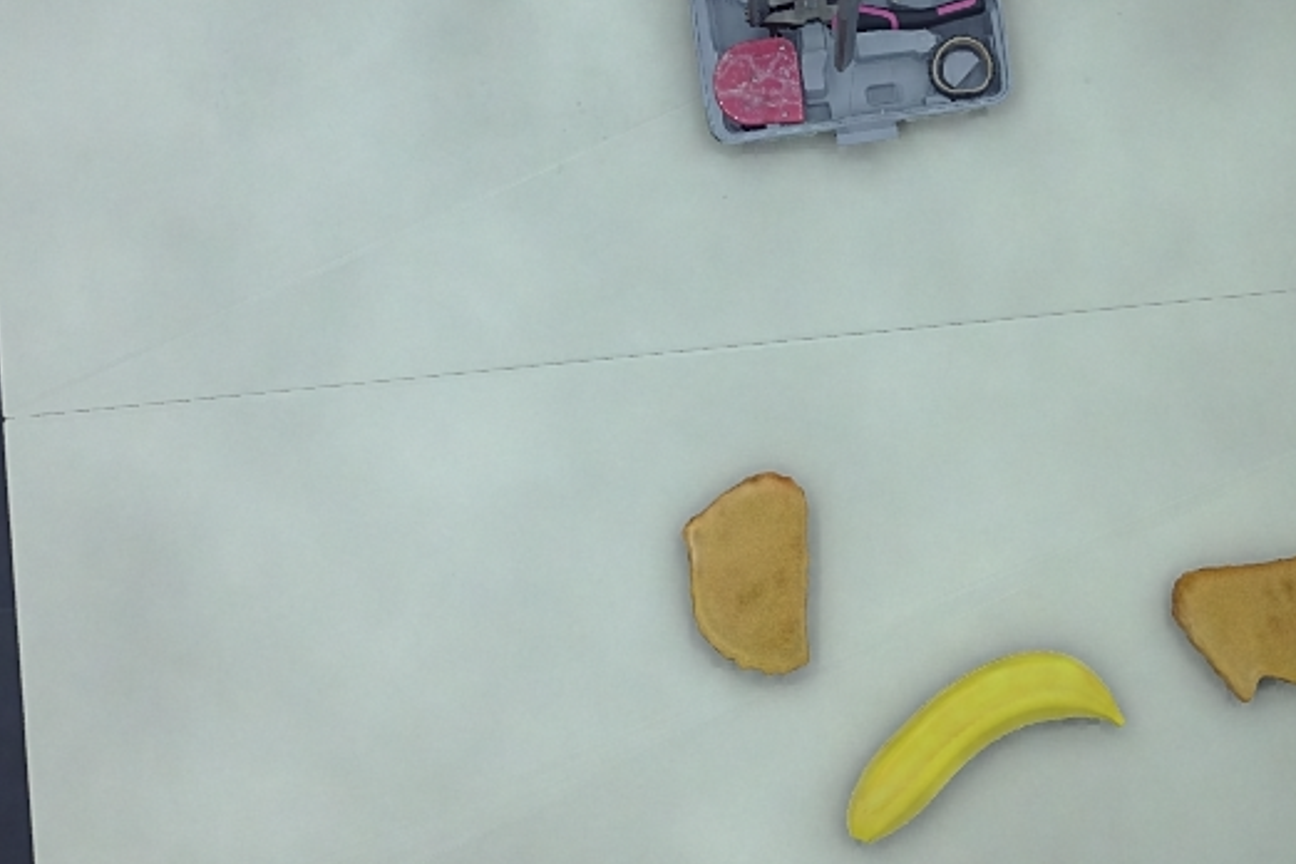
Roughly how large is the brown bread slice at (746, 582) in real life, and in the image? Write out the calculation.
Real span ≈ 11.9 cm
Endpoints: (742, 481), (750, 669)
Apparent span = √((750 − 742)² + (669 − 481)²) = 188 px
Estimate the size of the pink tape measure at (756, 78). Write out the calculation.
Real span ≈ 5.9 cm
Endpoints: (750, 39), (764, 127)
Apparent span = √((764 − 750)² + (127 − 39)²) = 89 px
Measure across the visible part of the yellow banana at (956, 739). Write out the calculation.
Real span ≈ 16.5 cm
Endpoints: (854, 787), (1094, 675)
Apparent span = √((1094 − 854)² + (787 − 675)²) = 265 px
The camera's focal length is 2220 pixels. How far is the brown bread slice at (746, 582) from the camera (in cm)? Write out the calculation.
Depth = focal length × real span ÷ apparent span = 2220 × 11.9 ÷ 188 = 140.5 cm
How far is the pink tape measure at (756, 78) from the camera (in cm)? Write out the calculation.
Depth = focal length × real span ÷ apparent span = 2220 × 5.9 ÷ 89 = 147.2 cm
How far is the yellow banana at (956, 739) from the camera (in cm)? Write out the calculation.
Depth = focal length × real span ÷ apparent span = 2220 × 16.5 ÷ 265 = 138.2 cm
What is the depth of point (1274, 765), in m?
1.393
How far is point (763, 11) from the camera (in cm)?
142.4
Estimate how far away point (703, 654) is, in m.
1.427
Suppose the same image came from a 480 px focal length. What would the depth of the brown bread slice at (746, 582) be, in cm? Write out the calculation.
Depth = focal length × real span ÷ apparent span = 480 × 11.9 ÷ 188 = 30.4 cm
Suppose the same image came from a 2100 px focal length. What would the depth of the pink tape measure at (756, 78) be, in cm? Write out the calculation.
Depth = focal length × real span ÷ apparent span = 2100 × 5.9 ÷ 89 = 139.2 cm
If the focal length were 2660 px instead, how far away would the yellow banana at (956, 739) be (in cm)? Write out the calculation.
Depth = focal length × real span ÷ apparent span = 2660 × 16.5 ÷ 265 = 165.6 cm
